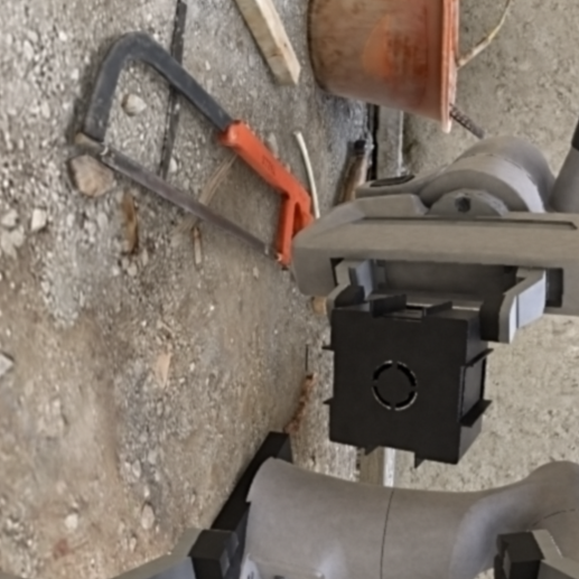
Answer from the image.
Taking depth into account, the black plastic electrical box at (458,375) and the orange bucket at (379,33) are 529 mm apart.
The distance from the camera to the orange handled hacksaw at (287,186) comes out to 569 mm.
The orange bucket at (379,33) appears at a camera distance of 589 mm.
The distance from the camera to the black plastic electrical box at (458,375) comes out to 202 mm.
